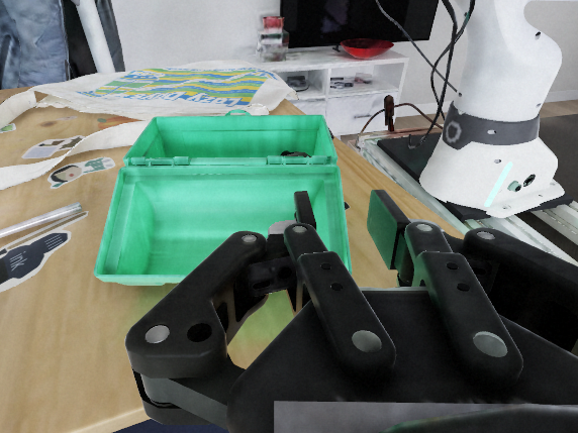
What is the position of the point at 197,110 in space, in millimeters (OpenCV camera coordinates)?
(-113, -130, 406)

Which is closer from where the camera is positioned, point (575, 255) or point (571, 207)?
point (575, 255)

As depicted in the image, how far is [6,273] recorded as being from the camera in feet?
0.682

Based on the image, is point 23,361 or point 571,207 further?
point 571,207

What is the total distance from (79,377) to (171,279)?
6.3cm

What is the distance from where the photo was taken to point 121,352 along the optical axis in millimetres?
169

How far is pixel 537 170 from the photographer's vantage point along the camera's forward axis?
0.569 metres

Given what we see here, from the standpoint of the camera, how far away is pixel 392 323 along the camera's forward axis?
87mm

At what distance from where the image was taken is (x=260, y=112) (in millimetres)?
399

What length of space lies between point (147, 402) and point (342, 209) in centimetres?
14.3

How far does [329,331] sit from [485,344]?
0.031 meters

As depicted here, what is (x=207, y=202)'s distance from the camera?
228mm

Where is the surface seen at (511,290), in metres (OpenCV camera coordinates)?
(0.074, 0.025, 0.122)

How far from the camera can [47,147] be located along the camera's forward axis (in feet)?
1.158

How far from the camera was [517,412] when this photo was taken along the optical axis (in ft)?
0.134

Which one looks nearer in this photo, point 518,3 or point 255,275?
point 255,275

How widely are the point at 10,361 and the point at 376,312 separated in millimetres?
186
